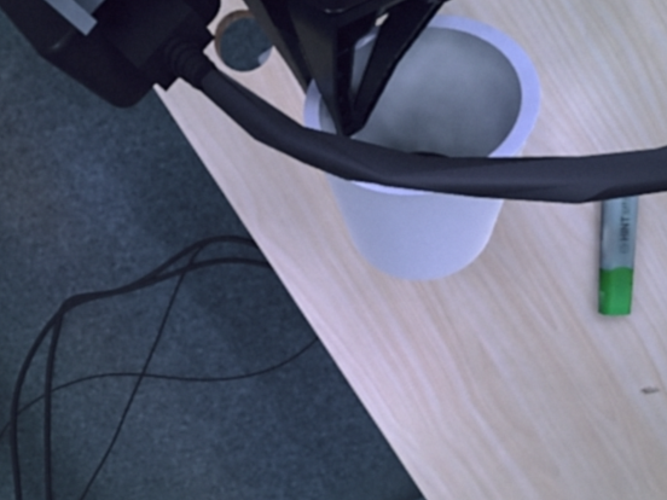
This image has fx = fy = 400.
Find the depth of the point at (268, 181).
=> 33.9 centimeters
Could you estimate how far the point at (574, 378) is from the camera?
=> 35.9 centimeters
Can you tell if the point at (627, 199) is more than 50 centimeters away from the camera?
=> no
